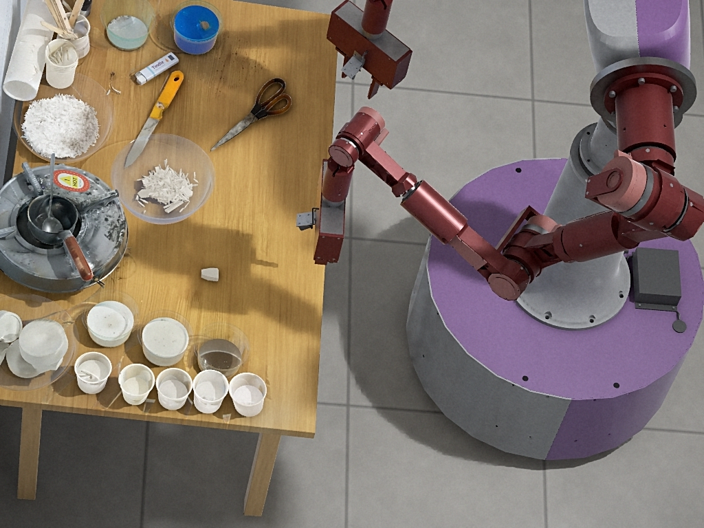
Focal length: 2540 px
Let me know the depth of the knife at pixel (148, 130). Give it in centimeters. No need to be exact. Say it as you would aloud.
Four hundred seventy-nine centimetres.
distance camera the clear tub at pixel (155, 338)
Give it in centimeters. No need to be exact. Say it as you would aloud.
Four hundred fifty-two centimetres.
dist the knife at pixel (148, 130) to the clear bowl at pixel (123, 177)? Give it in centimeters. No need to be exact. Say it as you would aloud.
Thirteen centimetres.
